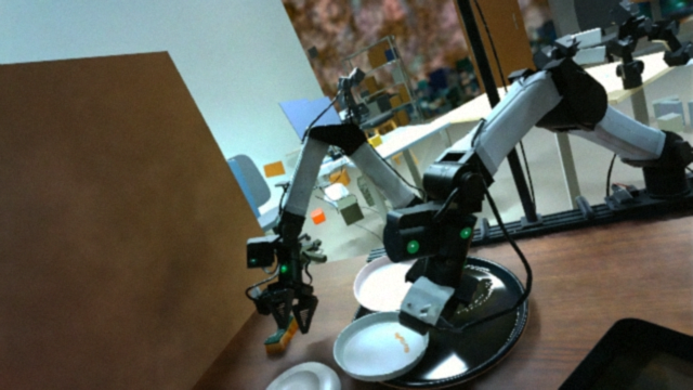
Which is closest to the camera between the light blue white plate near 367,345 and the surface at 502,146? Tell me briefly.
Answer: Going with the surface at 502,146.
Need to know if the surface at 255,309 is further from the camera than the surface at 365,150. Yes or no?
Answer: yes
What depth does the camera see the surface at 196,389 at? Roughly is fine. Tell me briefly.
Answer: That's 82 centimetres.
